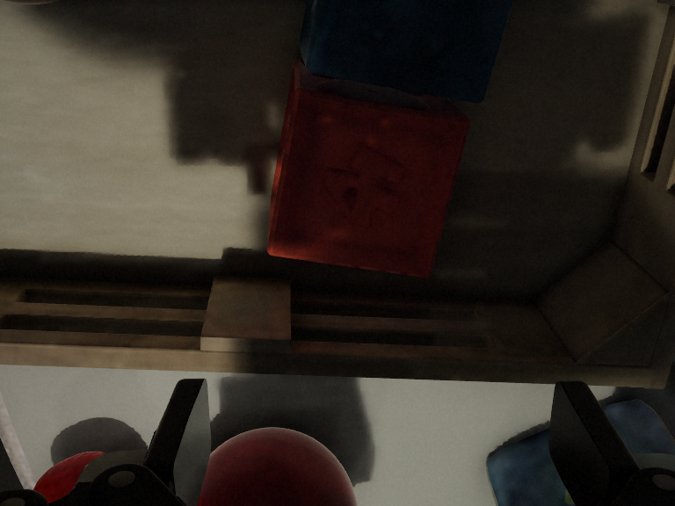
Okay, the spot at [200, 54] versus the spot at [521, 504]: which one's closer to the camera? Answer in JSON.
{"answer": "spot at [200, 54]"}
depth from camera for the spot at [361, 58]
Measure in cm. Round it. Answer in JSON.
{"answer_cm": 20}
Depth estimate for the spot at [31, 186], please. Measure in cm. Round it. Answer in JSON.
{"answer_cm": 26}
Find the distance between the spot at [521, 504] and the spot at [606, 280]. Measure in cm. Round it. Answer in JSON.
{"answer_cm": 10}
How far into the scene is the spot at [606, 280], counting from the camera? Measure in cm. Round it. Answer in JSON.
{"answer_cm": 27}
Give the depth of the spot at [416, 473] relative to the camera. Measure in cm. Round it. Answer in JSON.
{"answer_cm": 33}
